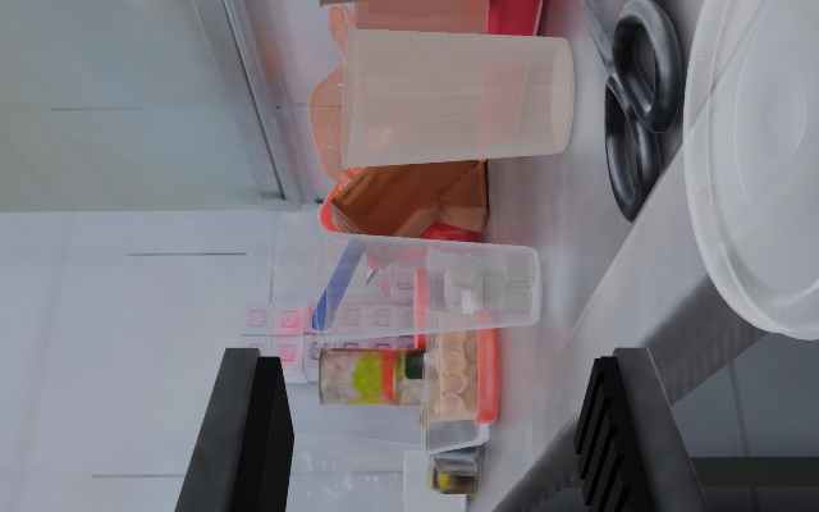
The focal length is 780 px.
From the end effector fingertips to the small translucent cup at (406, 100) it is 33.6 centimetres.
Along the camera's viewing axis, the clear plastic cup at (437, 286) is 54.5 centimetres out.
The black handled scissors at (628, 83) sits 22.1 centimetres from the gripper's fingertips.
With respect to the fingers, the clear plastic cup at (437, 286) is located on the right.
